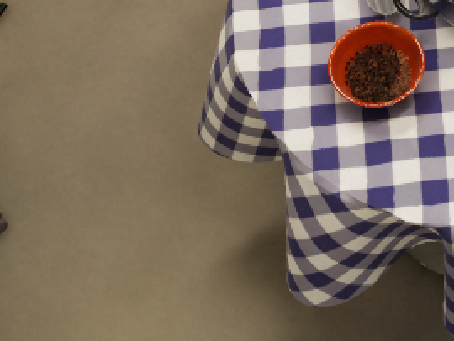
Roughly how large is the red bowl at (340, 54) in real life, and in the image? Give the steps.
Real size ≈ 16.3 cm
Opposite edges: (328, 64), (425, 64)
Size in the image = 425 - 328 = 97 px
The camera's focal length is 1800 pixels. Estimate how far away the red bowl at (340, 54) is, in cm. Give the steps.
Distance from the camera = focal length * real size / size in the image = 1800 * 16.3 / 97 = 302.5 cm
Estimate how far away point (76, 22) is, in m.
4.12
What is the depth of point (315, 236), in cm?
311.5
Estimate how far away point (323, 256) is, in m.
3.15
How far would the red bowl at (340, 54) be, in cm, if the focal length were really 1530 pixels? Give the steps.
Distance from the camera = focal length * real size / size in the image = 1530 * 16.3 / 97 = 257.1 cm
